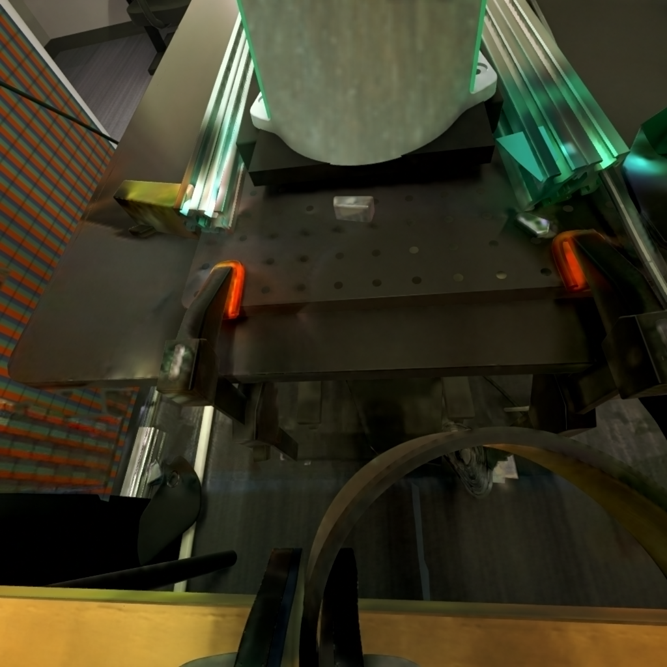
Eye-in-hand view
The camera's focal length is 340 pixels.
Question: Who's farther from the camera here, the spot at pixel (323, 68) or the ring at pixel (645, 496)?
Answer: The spot at pixel (323, 68).

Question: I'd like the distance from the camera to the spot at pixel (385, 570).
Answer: 84.8 cm.

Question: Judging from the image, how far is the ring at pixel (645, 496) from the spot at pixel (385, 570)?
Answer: 97.5 cm.

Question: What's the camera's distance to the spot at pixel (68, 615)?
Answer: 15.6 cm.

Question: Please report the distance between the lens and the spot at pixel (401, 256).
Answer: 22.7 cm.

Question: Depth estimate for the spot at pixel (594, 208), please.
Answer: 22.0 cm.

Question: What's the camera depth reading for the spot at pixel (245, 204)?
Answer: 27.9 cm.

